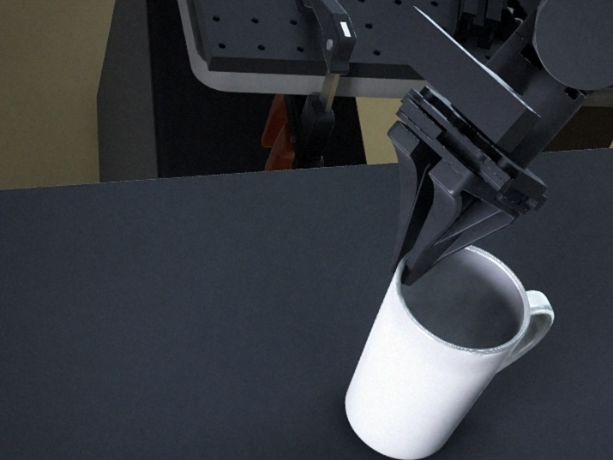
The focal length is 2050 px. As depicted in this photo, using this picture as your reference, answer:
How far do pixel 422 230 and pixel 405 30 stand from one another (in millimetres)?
141

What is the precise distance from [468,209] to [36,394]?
0.949ft

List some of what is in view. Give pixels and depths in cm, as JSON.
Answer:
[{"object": "white mug", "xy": [447, 365], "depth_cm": 119.4}]

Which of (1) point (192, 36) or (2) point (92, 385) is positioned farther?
(1) point (192, 36)

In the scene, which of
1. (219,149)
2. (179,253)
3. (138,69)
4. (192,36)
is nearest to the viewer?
(179,253)

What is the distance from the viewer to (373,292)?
4.505ft

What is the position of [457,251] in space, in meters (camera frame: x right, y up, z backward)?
(0.090, -0.013, -1.224)

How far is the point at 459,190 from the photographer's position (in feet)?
3.69

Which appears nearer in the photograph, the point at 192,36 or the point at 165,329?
the point at 165,329

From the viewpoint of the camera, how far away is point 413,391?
4.006 ft

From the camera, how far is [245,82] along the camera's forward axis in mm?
1525

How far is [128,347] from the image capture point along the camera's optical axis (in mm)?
1296

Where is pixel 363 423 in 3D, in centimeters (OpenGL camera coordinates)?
(3.6, -12.0, -126.8)

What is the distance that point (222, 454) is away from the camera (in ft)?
4.11

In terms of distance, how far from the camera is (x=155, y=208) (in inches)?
54.46

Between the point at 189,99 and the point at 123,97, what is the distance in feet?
0.76

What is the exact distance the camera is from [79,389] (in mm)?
1265

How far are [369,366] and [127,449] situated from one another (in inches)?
6.10
